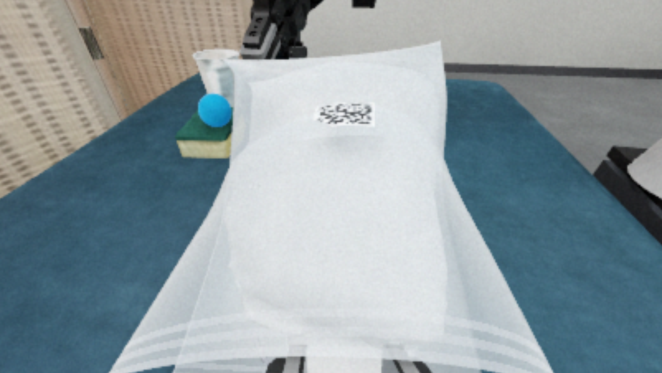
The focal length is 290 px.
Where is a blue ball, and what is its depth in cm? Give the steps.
Position in the image: (220, 111)
Edges: (198, 109), (231, 109)
Apparent size = 231 − 198 = 33 px
Real size ≈ 4.2 cm
Depth = focal length × real size ÷ apparent size = 290 × 4.2 ÷ 33 = 36.9 cm
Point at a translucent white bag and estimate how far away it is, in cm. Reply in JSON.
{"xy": [293, 187], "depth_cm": 15.3}
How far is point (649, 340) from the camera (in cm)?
21.2
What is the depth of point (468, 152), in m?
0.421
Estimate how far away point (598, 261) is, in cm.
26.8
